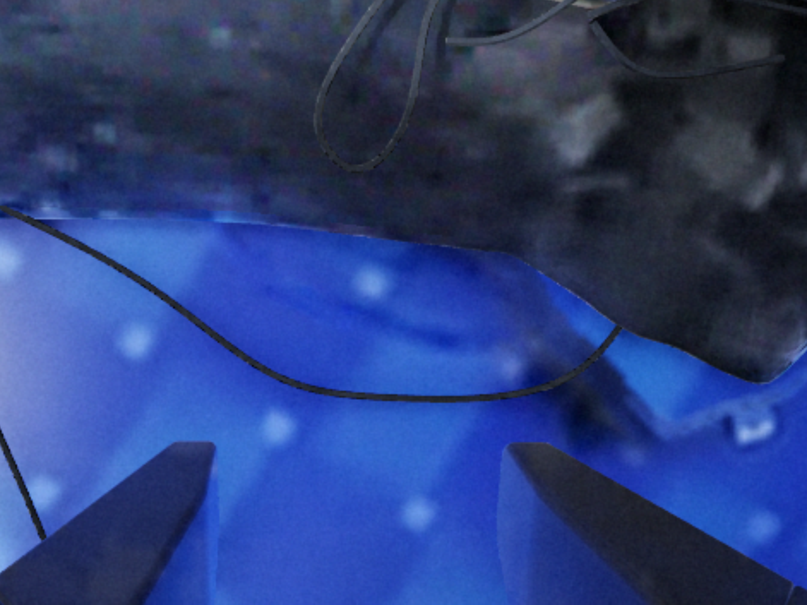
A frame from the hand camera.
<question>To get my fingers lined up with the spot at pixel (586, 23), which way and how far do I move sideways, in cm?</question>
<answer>It comes to 2.9 centimeters to the right.</answer>
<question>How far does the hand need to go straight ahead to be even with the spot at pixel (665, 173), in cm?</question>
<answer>Looks like 4.3 centimeters.</answer>
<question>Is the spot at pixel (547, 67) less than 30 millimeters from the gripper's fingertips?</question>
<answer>no</answer>
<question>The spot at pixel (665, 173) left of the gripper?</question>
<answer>no</answer>
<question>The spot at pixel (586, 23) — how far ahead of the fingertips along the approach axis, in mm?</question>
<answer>41 millimeters along the approach axis.</answer>
